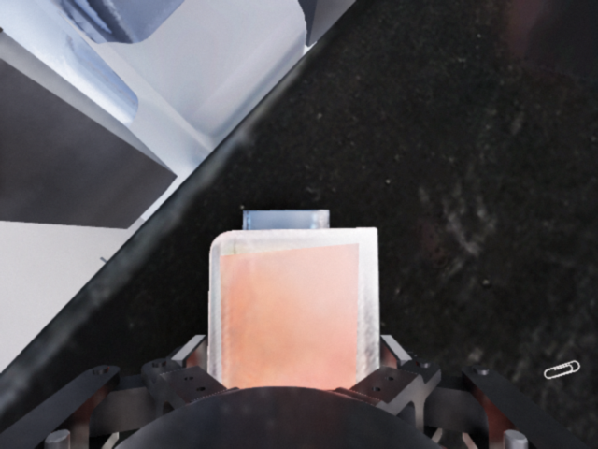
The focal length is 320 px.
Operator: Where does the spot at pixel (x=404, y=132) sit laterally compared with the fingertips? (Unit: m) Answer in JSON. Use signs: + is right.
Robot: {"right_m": 0.078}
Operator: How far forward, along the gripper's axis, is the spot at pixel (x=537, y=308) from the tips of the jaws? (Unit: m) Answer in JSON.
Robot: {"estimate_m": 0.062}
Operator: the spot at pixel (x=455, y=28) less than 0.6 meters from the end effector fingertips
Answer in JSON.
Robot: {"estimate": true}
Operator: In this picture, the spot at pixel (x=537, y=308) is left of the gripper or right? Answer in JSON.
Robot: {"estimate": "right"}
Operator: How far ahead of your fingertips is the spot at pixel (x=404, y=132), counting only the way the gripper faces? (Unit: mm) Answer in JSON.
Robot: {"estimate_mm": 55}
